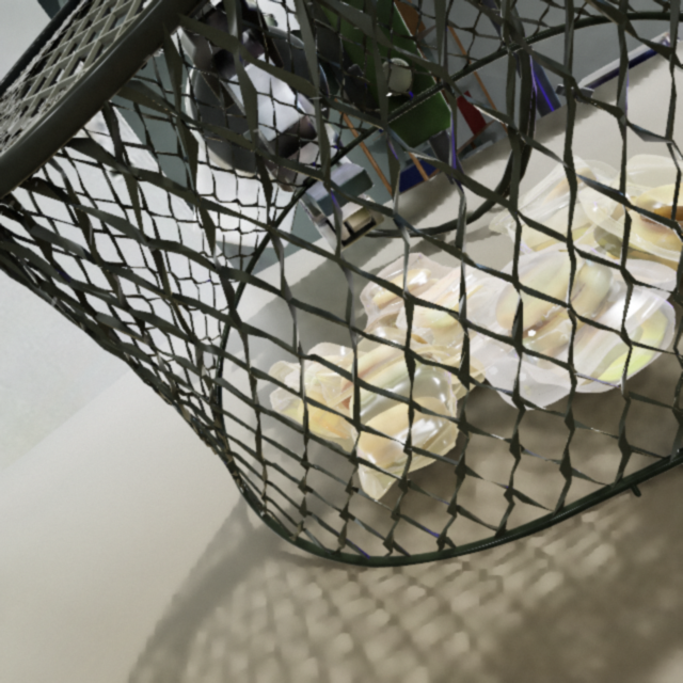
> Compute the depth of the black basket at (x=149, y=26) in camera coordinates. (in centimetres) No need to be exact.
About 6 centimeters.
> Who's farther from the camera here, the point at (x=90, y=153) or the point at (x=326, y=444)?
The point at (x=326, y=444).
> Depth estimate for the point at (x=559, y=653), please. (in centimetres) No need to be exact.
About 9 centimeters.
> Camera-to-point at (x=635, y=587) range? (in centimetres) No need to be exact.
About 9 centimeters.
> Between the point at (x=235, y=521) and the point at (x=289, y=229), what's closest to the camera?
The point at (x=235, y=521).
